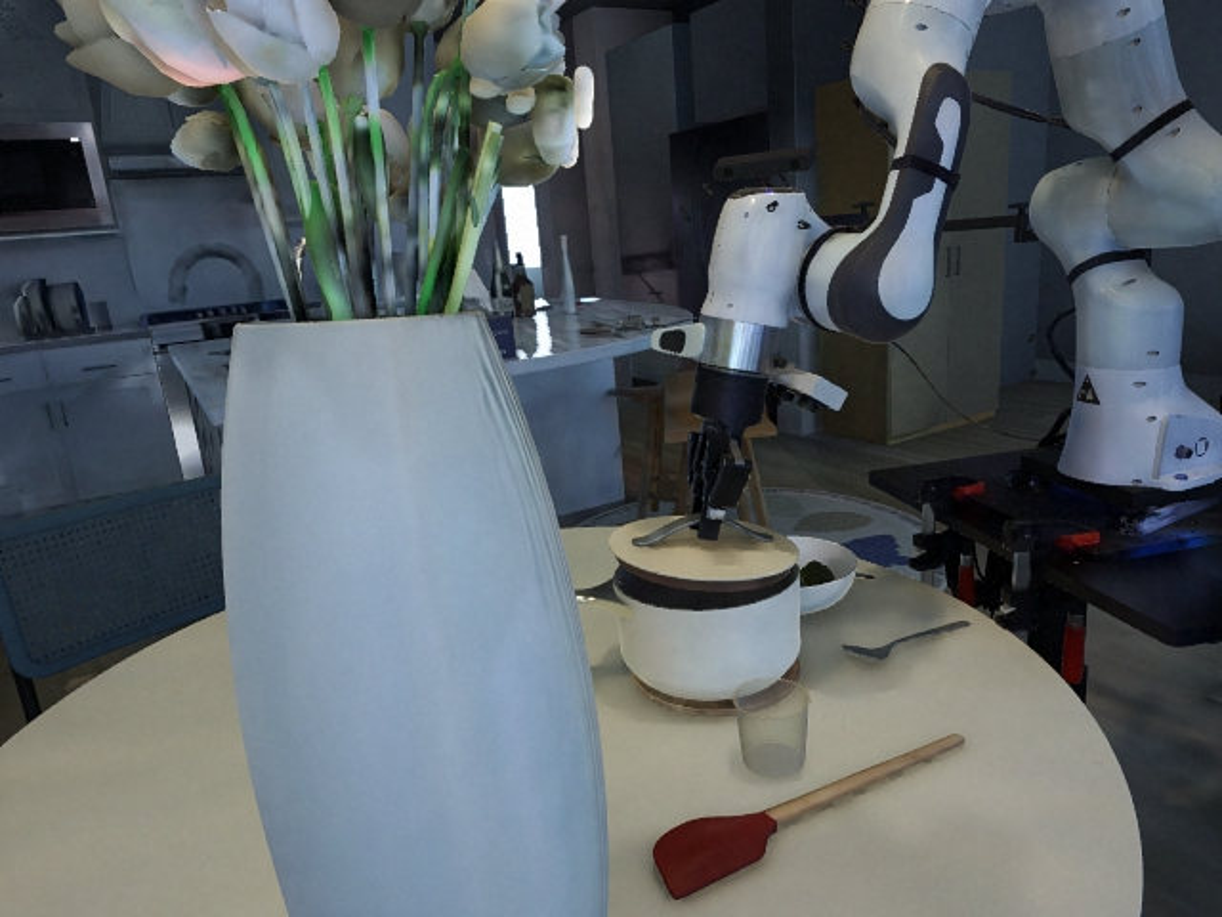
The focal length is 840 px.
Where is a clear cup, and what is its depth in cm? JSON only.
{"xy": [778, 736], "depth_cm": 73.0}
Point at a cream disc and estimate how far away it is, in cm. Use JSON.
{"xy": [669, 545], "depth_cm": 88.4}
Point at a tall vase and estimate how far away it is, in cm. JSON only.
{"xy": [340, 610], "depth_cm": 37.4}
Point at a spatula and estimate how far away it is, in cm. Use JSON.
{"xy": [690, 851], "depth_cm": 64.4}
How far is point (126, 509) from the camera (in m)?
1.54
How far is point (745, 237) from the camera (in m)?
0.79
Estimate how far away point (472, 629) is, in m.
0.38
